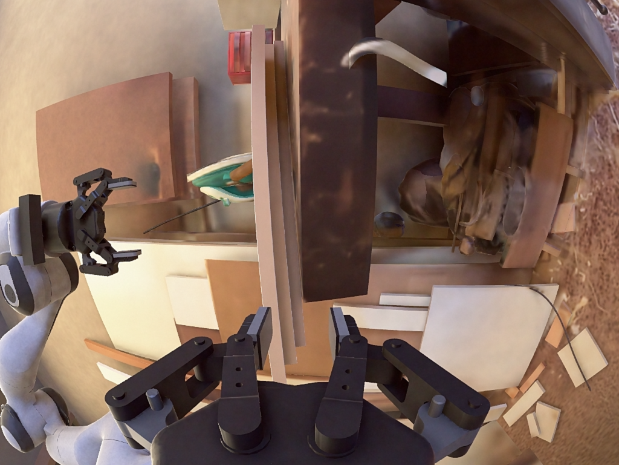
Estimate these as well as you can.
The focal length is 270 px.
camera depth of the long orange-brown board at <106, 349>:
960 mm
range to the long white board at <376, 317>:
735 mm
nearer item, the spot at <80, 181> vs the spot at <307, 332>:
The spot at <80, 181>
